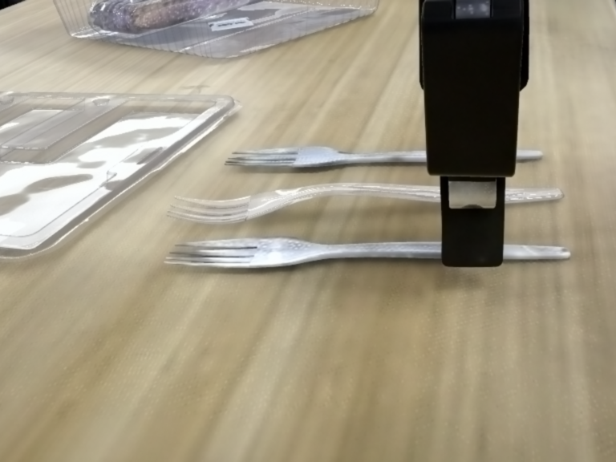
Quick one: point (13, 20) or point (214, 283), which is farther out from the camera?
Point (13, 20)

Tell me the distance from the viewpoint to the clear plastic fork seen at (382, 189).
Approximately 38.0cm

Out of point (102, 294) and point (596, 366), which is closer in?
Point (596, 366)

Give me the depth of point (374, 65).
Approximately 61.7cm

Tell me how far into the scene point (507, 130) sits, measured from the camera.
Approximately 24.9cm

